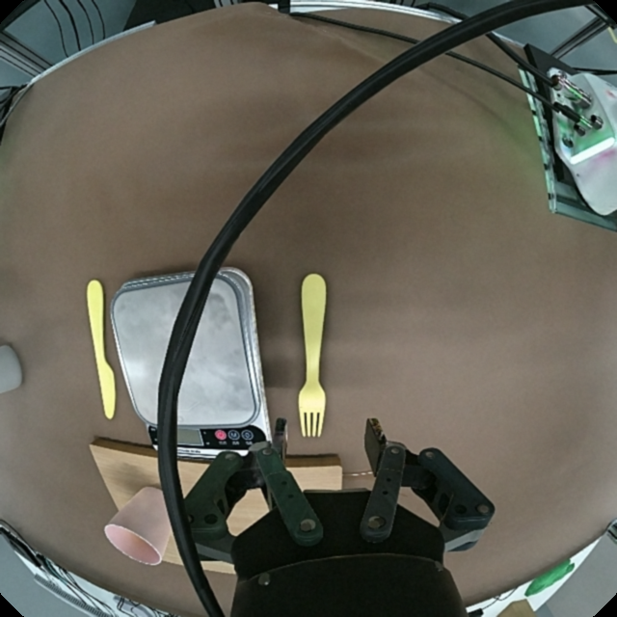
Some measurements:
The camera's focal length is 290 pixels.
The pink cup at (132,537) sits 0.24 m from the camera.
Between the yellow fork at (307,403) and the spot at (466,285), the distance is 0.20 m.
Measured in 3D, the distance from the spot at (233,163) to the yellow knife at (96,326) is 0.23 m.
The actual distance between the pink cup at (132,537) and the spot at (196,185) is close to 0.43 m.
The yellow knife at (96,326) sits 0.27 m from the camera.
Seen from the camera, the spot at (373,52) lies at a depth of 0.23 m.
